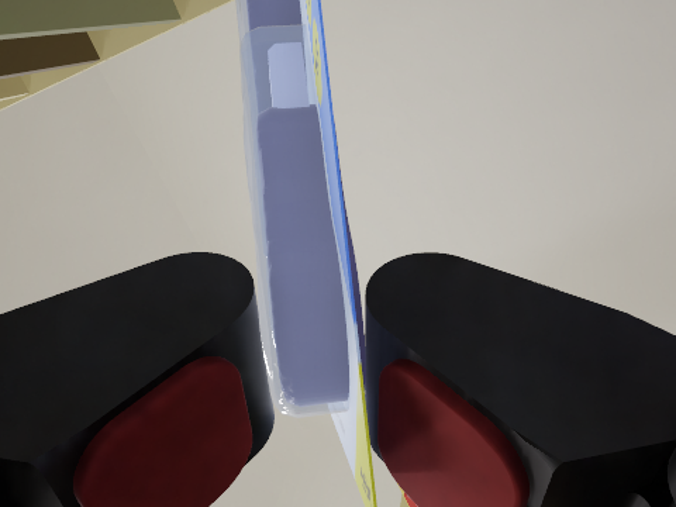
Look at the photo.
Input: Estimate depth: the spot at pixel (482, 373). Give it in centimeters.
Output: 8.2 centimeters
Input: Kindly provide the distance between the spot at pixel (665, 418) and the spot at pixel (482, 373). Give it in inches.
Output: 1.0 inches
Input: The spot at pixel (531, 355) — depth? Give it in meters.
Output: 0.084 meters
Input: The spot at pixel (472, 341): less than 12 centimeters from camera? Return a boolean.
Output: True
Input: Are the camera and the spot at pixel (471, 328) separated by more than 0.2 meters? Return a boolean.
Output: False
